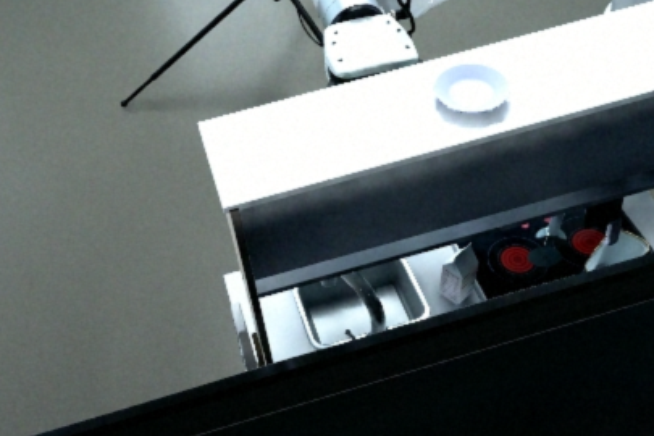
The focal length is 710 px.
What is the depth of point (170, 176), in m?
2.029
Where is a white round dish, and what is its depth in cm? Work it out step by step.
Position in the image: (451, 86)
Opposite edges: (433, 88), (510, 88)
Span in pixels = 510 − 433 = 77 px
Physical span ≈ 7.2 cm
Depth = focal length × physical span ÷ span in pixels = 710 × 7.2 ÷ 77 = 66.4 cm
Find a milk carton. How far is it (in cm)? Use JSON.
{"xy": [451, 283], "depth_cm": 106.4}
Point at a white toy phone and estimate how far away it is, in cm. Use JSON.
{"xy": [246, 349], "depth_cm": 90.8}
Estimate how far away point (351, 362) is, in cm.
32.3
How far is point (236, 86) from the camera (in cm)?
223.2
